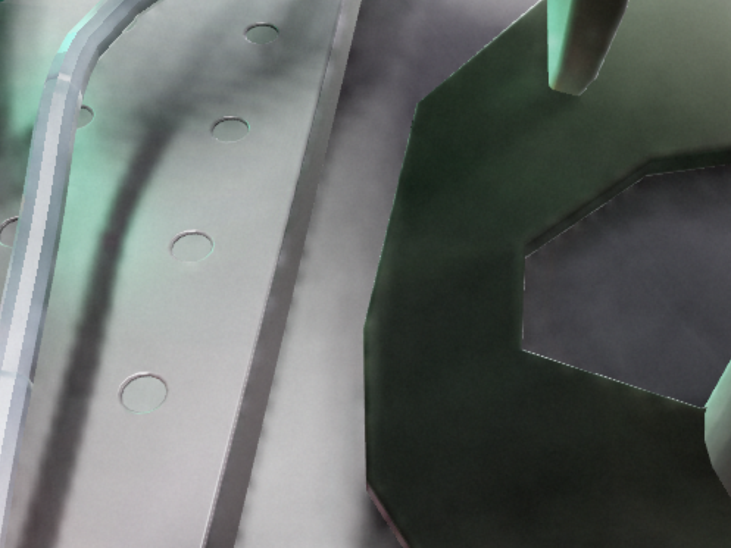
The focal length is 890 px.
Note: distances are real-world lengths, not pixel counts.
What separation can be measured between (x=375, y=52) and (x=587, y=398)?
0.09 m

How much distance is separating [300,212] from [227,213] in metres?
0.01

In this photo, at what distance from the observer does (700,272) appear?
14.4 centimetres

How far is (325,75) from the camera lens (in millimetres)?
158

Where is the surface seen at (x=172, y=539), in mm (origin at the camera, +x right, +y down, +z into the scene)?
(-22, 31, 102)

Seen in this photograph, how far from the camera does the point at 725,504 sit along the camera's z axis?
0.11 meters

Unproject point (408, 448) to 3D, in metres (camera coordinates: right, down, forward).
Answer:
(0.006, 0.024, 0.118)

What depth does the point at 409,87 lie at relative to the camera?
175 mm

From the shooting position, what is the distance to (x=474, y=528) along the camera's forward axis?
4.36 inches

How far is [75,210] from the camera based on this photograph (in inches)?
5.39

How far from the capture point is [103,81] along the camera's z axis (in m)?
0.16

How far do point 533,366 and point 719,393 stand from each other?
2.5 cm

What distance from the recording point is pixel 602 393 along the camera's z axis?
12.3cm

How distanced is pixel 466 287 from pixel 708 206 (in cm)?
4.8

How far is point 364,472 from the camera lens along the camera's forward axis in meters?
0.12

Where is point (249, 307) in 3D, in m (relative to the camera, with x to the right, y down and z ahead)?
(-0.016, 0.005, 0.124)
